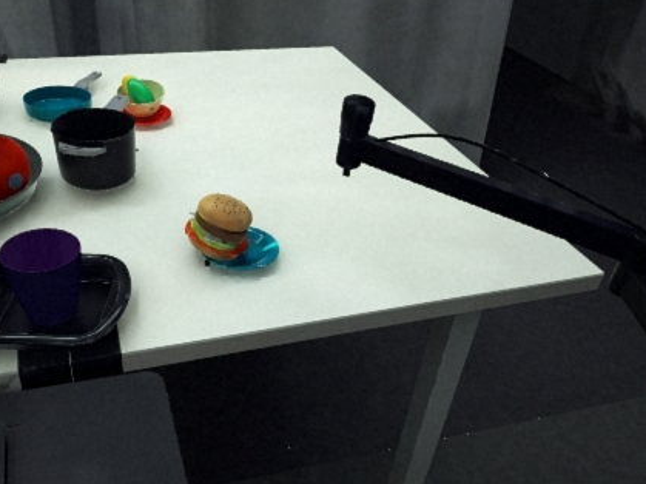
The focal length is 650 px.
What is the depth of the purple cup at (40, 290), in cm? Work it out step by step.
Physical size: about 10.1 cm
Edge pixels: (40, 228), (40, 324)
Size in the image = 324 - 228 = 96 px
Distance from the camera = focal length * physical size / size in the image = 650 * 10.1 / 96 = 68.4 cm
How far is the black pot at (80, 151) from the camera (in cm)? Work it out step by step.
Physical size: about 11.0 cm
Edge pixels: (57, 155), (135, 137)
Size in the image = sqrt((135 - 57)^2 + (155 - 137)^2) = 80 px
Distance from the camera = focal length * physical size / size in the image = 650 * 11.0 / 80 = 89.4 cm
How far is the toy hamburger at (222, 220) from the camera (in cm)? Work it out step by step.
Physical size: about 7.5 cm
Edge pixels: (209, 257), (231, 197)
Size in the image = sqrt((231 - 209)^2 + (257 - 197)^2) = 64 px
Distance from the camera = focal length * physical size / size in the image = 650 * 7.5 / 64 = 76.2 cm
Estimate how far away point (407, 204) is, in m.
0.936
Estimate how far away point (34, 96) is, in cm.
113.1
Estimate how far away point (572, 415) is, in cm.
167.9
